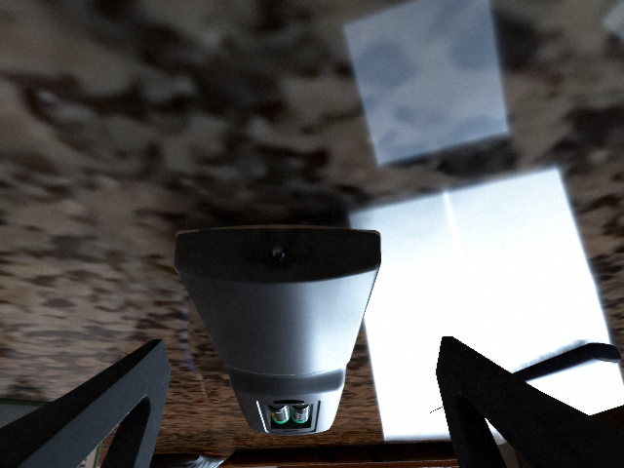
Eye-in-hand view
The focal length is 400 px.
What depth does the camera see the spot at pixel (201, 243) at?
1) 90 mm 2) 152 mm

1) 90 mm

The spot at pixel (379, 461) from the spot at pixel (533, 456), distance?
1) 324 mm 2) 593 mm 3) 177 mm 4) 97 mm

2) 593 mm

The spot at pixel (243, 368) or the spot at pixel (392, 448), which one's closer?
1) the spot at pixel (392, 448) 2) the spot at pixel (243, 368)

2) the spot at pixel (243, 368)

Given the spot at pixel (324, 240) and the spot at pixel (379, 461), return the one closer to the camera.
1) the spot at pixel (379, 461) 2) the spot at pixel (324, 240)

2) the spot at pixel (324, 240)

